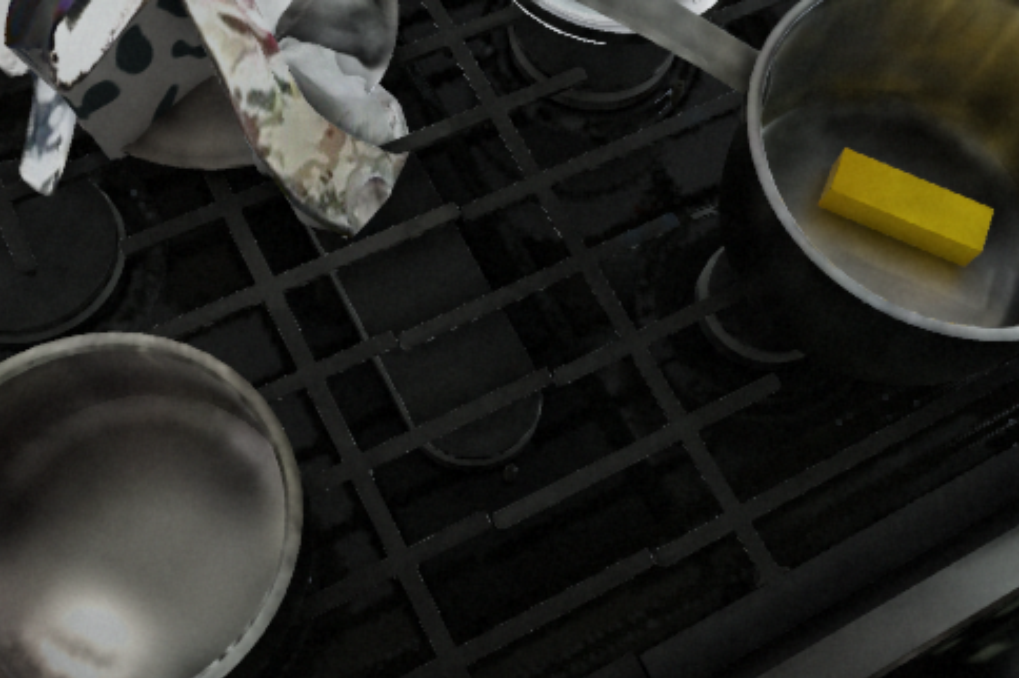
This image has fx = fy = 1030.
The longest side of the yellow block is approximately 0.085m.
The floral white cloth at pixel (331, 114) has a depth from the camera of 0.532m.
A grasp on the yellow block requires a jaw opening of about 0.032m.
The distance from the camera to the stove grates at pixel (984, 493) is 0.513m.
Between the yellow block and the steel saucepan at pixel (144, 580), the one more in the foreground is the steel saucepan.
